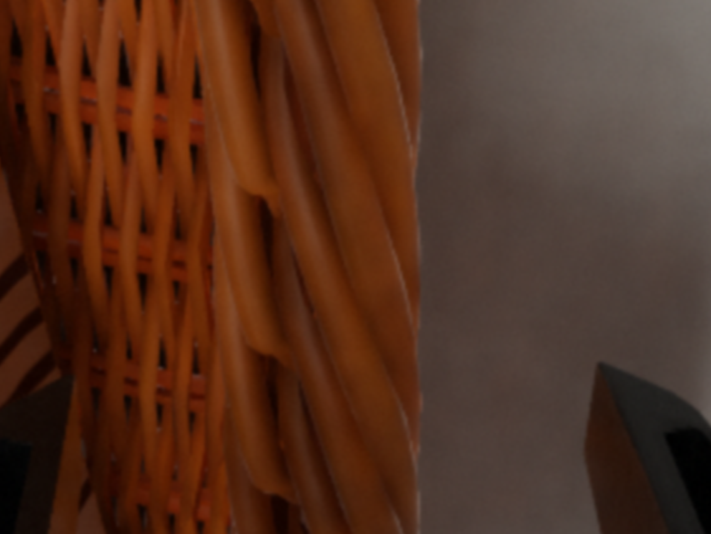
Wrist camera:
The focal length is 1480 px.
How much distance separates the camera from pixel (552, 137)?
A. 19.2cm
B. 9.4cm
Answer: A
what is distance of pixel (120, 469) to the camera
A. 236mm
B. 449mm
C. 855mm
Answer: A
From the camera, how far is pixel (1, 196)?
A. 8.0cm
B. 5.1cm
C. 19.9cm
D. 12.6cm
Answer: C
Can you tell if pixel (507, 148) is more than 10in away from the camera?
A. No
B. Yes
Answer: A
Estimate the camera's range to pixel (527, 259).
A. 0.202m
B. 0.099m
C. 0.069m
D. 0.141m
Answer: A
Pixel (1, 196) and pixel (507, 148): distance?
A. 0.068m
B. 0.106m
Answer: A
